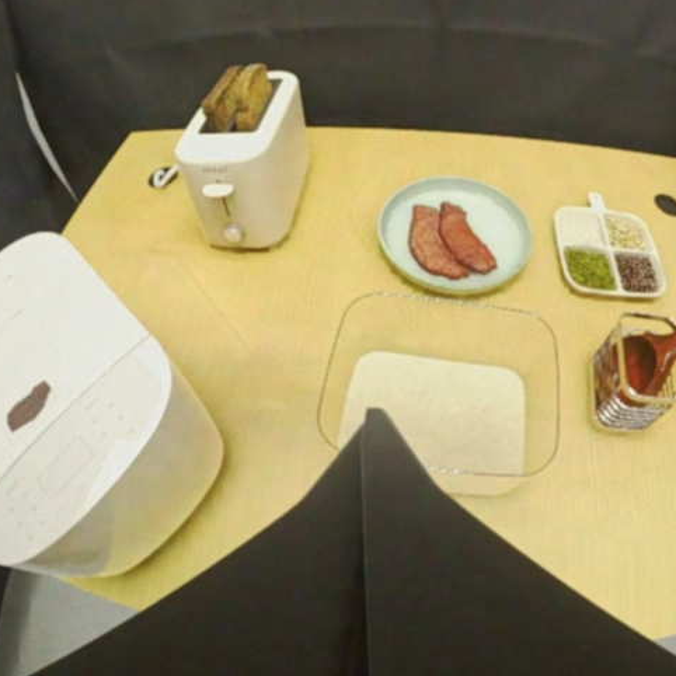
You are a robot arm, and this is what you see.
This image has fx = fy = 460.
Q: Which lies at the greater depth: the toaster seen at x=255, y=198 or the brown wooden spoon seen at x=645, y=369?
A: The toaster.
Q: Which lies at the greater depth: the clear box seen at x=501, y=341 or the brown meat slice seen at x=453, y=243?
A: The brown meat slice.
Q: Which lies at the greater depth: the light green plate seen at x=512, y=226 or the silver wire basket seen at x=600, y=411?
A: The light green plate.
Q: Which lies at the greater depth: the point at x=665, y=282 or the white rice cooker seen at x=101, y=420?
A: The point at x=665, y=282.
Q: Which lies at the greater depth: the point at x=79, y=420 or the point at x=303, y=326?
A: The point at x=303, y=326.
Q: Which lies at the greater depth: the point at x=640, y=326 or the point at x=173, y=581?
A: The point at x=640, y=326.
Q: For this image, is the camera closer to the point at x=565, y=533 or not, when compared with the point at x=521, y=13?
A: Yes.
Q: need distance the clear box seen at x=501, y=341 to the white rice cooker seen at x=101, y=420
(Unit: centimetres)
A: 37.4 centimetres.
